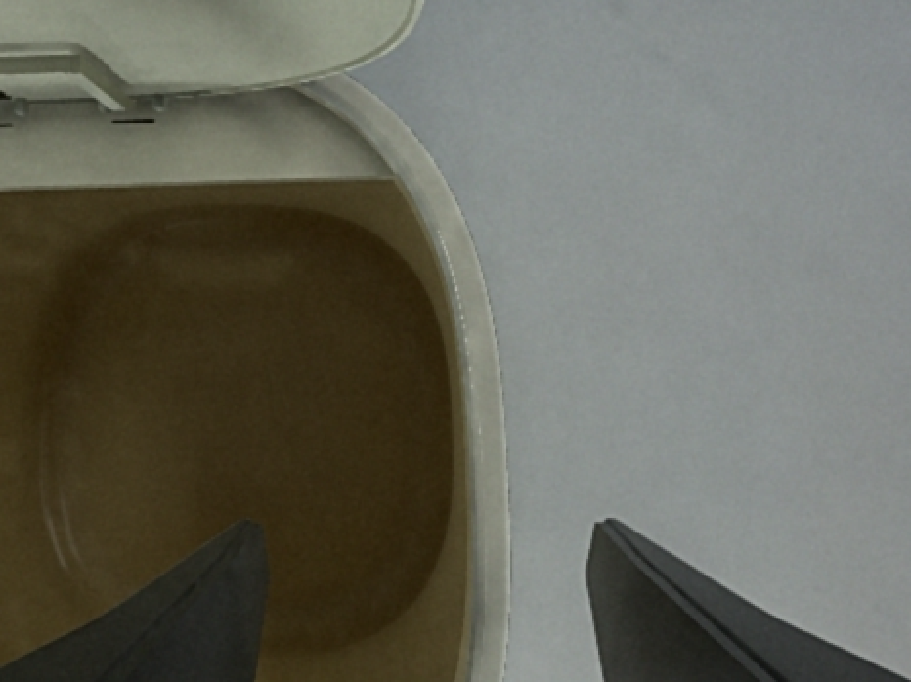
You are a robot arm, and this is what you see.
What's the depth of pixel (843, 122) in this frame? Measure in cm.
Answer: 27.4 centimeters.
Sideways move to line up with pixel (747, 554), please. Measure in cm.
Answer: Right: 9.3 centimeters.
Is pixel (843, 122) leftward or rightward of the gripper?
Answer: Right.
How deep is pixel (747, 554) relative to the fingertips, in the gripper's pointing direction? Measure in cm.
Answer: 8.3 centimeters.
